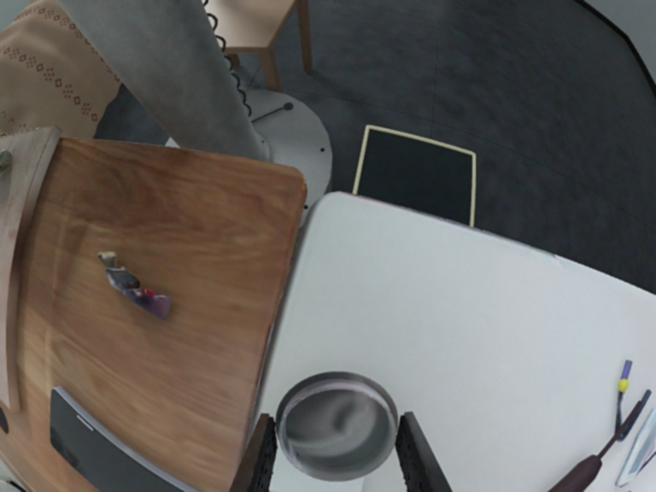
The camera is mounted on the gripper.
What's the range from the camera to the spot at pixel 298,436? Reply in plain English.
Somewhere near 11.3 centimeters.
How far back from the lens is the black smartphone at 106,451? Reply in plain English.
It's about 13.1 centimeters away.
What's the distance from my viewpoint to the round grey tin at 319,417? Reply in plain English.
Close to 11.5 centimeters.
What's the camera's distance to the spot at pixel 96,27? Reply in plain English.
16.7 centimeters or so.
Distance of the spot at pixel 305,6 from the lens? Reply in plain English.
Its depth is about 73.3 centimeters.
